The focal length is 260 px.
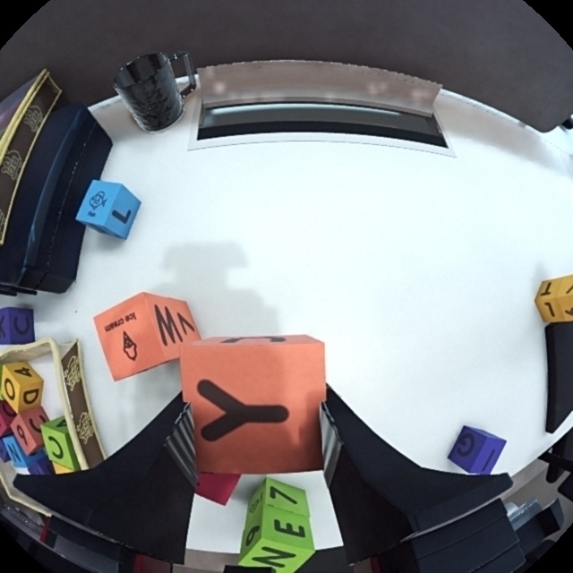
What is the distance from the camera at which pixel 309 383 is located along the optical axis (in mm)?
80

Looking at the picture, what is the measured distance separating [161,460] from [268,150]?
0.31 meters

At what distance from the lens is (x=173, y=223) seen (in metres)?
0.26

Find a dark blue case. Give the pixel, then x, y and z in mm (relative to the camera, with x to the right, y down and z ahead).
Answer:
(63, 168), at (-252, -133, 188)

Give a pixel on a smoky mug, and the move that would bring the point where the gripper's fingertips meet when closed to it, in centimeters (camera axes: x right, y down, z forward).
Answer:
[156, 87], offset (-13.8, -27.1, 10.3)

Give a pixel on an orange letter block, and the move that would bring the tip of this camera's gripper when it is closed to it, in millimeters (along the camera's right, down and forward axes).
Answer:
(274,397), offset (8, -4, -23)

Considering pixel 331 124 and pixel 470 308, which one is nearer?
pixel 470 308

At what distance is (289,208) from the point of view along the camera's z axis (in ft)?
0.88

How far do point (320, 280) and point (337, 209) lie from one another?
83 millimetres

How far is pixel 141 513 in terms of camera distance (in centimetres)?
3.8

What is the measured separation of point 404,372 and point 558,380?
32.9 cm

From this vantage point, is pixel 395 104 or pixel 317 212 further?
pixel 395 104

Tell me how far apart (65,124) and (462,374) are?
580 millimetres

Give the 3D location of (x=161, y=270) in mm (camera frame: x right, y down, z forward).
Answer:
(-135, -17, 254)

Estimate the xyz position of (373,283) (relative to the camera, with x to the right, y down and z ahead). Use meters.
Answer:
(0.093, -0.003, 0.261)

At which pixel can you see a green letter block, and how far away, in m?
(284, 530), 0.148 m

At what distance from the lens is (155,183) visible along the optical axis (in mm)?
268

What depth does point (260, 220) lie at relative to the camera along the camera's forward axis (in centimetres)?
26.5

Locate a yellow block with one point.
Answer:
(30,388)

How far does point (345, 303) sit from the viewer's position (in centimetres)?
25.7

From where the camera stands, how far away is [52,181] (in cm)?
17.9

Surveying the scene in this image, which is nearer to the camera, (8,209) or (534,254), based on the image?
(8,209)
